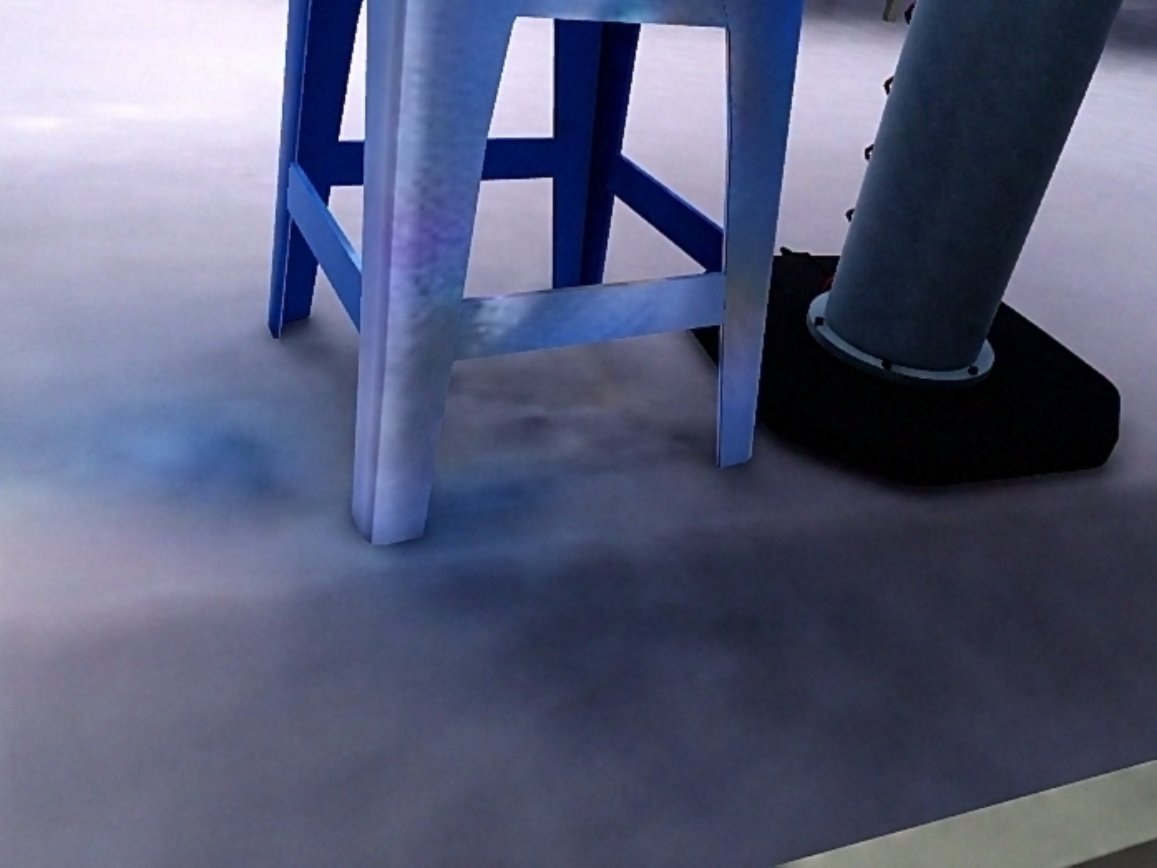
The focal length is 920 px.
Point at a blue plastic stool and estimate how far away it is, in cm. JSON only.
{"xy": [439, 53], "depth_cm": 54.4}
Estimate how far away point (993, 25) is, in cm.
80.0
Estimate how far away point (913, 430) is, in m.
0.888
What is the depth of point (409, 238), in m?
0.587
